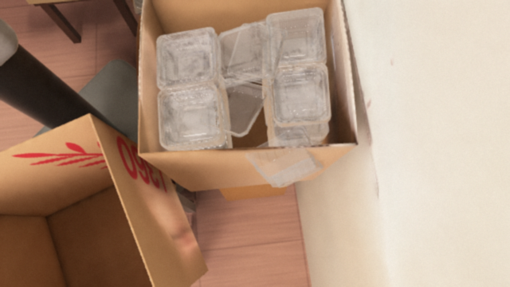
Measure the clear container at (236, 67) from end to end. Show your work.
Physical size ≈ 9.3 cm
Endpoints: (217, 56), (274, 51)
Size in pixels = √((274 - 217)² + (56 - 51)²) = 57 px
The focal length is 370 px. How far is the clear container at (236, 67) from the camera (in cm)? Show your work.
Depth = focal length · physical size / size in pixels = 370 · 9.3 / 57 = 60.4 cm
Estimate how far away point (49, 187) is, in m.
0.71
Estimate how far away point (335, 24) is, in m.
0.62
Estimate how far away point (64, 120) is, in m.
1.02
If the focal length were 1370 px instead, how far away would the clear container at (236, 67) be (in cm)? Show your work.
Depth = focal length · physical size / size in pixels = 1370 · 9.3 / 57 = 223.5 cm
